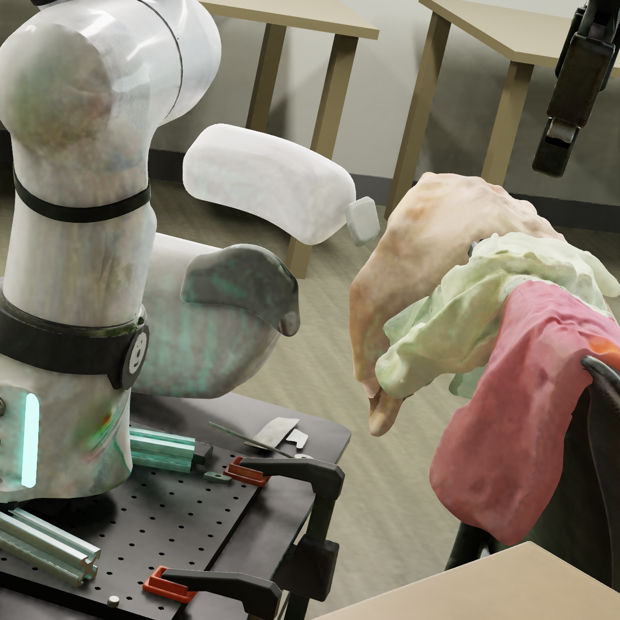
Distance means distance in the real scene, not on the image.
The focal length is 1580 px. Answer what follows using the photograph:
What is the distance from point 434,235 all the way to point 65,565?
0.48 metres

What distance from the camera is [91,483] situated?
125.6 centimetres

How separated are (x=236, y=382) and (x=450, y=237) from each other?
0.786 ft

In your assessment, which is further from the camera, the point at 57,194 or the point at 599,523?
the point at 599,523

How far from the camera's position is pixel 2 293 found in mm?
1240

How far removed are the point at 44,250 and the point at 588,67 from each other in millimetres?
437

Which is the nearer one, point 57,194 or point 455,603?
point 455,603

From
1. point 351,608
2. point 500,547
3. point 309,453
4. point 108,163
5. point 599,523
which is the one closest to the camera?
point 351,608

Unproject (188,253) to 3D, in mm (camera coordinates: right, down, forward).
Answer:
(-114, -53, 1483)

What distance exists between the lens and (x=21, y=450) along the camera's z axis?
4.035 feet

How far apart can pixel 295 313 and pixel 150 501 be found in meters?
0.21

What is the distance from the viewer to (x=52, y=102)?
1.07 m

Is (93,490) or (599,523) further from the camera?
(599,523)

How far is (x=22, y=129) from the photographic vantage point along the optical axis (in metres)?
1.09

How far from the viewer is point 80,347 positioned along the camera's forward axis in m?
1.21

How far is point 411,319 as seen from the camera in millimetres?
1424

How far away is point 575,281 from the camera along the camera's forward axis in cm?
136.2

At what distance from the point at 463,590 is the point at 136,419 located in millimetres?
574

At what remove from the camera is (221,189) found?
4.788 ft

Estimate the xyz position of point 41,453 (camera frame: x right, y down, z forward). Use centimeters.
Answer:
(-20.8, 11.1, 122.6)

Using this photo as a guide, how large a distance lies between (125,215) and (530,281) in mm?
354

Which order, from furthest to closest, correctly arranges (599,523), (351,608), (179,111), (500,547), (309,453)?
(500,547)
(309,453)
(599,523)
(179,111)
(351,608)

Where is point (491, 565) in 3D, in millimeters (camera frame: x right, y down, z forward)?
(120, 169, 1042)
